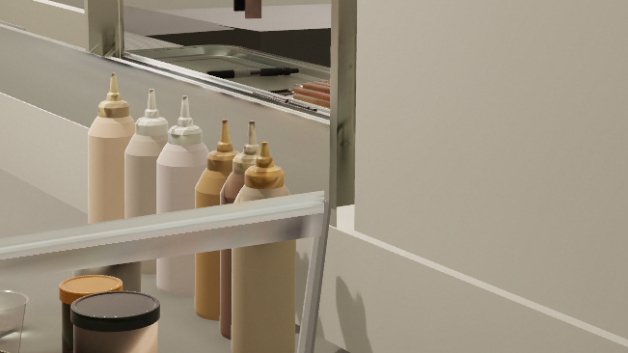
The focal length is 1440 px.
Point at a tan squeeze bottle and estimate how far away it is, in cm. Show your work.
Position in the image: (272, 304)
Endpoints: (231, 301), (294, 301)
Span in pixels = 294 - 231 = 63 px
Actual span ≈ 5.5 cm
Distance = focal length * actual span / span in pixels = 1440 * 5.5 / 63 = 125.7 cm
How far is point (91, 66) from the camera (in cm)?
172.3
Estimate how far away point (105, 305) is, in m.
1.141
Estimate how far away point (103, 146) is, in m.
1.547
